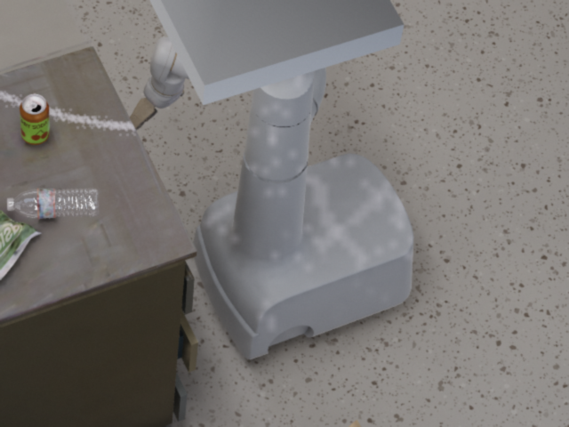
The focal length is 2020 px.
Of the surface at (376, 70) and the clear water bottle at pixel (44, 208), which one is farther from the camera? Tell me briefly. I think the surface at (376, 70).
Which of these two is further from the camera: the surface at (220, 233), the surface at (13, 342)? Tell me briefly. The surface at (220, 233) is farther.
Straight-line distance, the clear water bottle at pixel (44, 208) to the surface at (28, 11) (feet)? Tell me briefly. Estimated: 5.2 feet.
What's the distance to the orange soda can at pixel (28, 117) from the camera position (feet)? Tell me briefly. Around 14.7 feet.
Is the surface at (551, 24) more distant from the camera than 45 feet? nope
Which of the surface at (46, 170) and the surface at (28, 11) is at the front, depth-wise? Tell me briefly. The nearer one is the surface at (46, 170).
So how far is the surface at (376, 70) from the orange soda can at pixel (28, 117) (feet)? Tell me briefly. That's roughly 5.3 feet.
